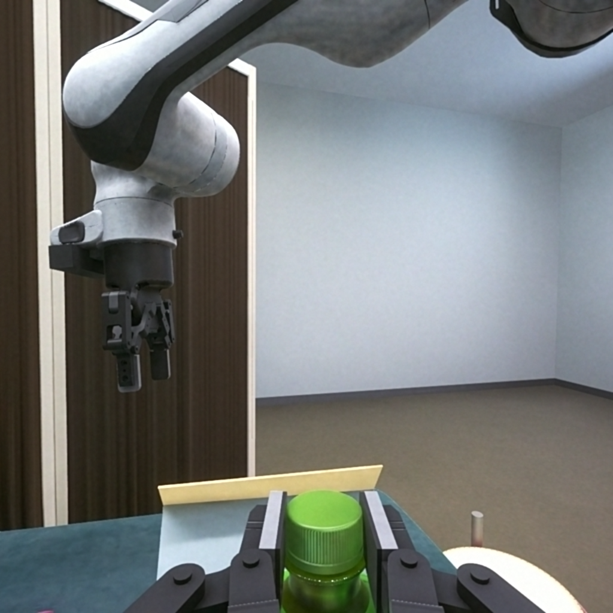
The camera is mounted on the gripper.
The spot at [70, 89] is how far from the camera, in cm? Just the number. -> 31.4
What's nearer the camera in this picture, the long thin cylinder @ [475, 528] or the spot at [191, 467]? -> long thin cylinder @ [475, 528]
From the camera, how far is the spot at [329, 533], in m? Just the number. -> 0.134
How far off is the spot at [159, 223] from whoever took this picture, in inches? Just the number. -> 17.1
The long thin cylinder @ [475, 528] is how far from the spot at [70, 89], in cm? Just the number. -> 100.8
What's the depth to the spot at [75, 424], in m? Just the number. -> 0.832
